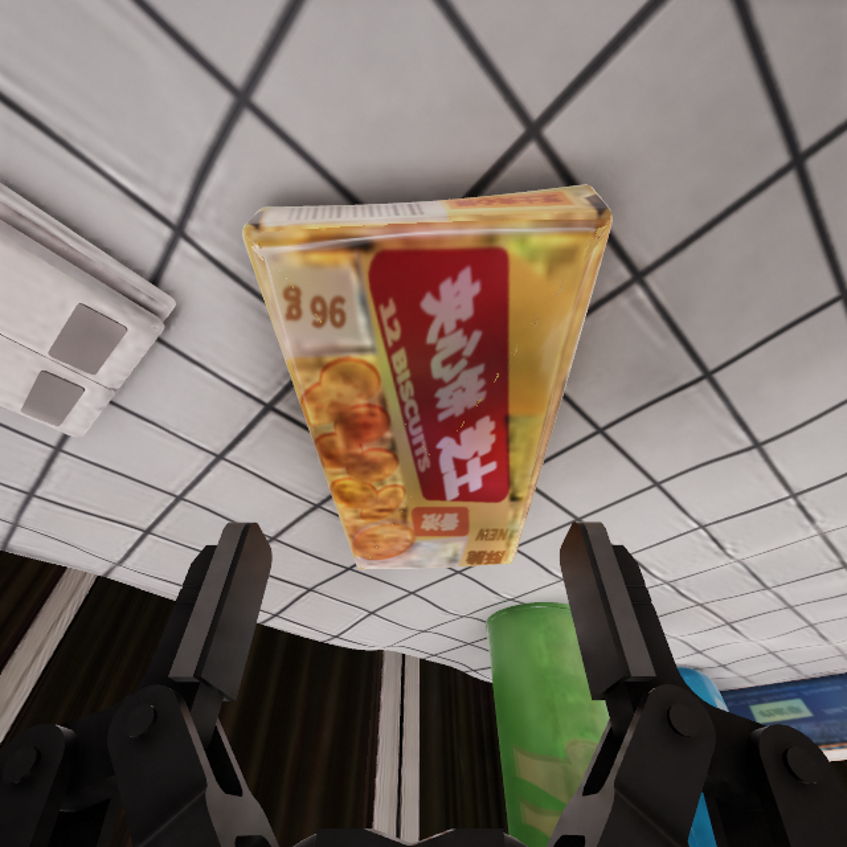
Where is pixel (659, 384) left-right relative to the gripper fingers, and how far? Use cm. A rough figure will do.
Answer:
I'd say 8 cm to the right.
Would the gripper have to move left or right to meet pixel (774, 244)?
Answer:
From what I can see, right.
If the gripper were to line up with pixel (360, 113), would it shift left or right?
Answer:
Left!
